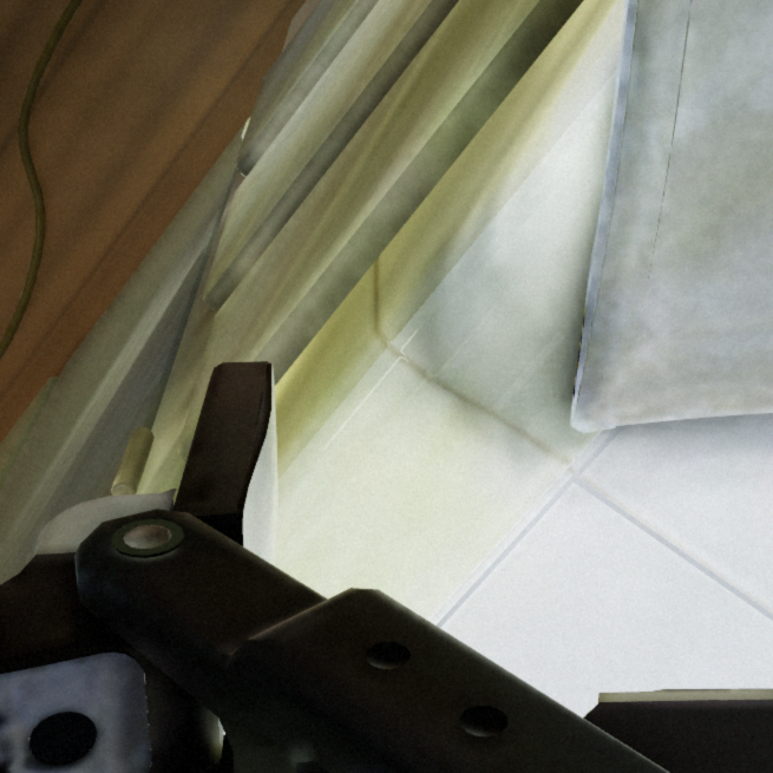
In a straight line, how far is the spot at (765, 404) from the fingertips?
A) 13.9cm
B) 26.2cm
A
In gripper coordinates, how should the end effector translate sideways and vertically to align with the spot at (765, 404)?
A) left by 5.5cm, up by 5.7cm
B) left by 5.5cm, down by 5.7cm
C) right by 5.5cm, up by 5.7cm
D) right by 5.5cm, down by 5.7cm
D
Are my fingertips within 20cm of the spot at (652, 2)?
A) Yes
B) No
A
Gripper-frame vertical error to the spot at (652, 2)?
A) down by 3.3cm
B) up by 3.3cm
B
